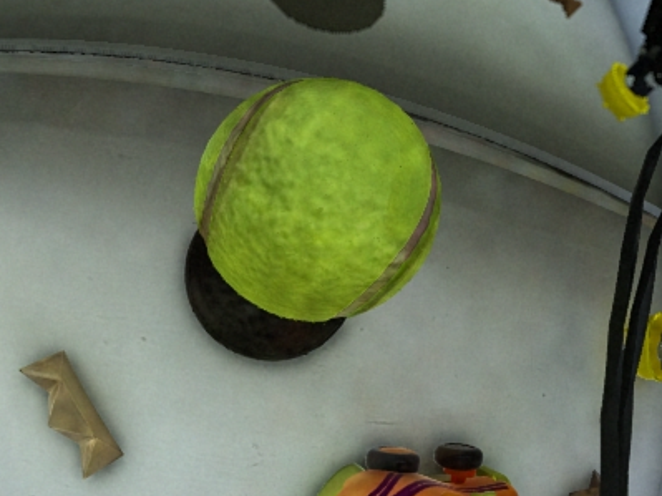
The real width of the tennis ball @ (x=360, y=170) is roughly 5 centimetres.
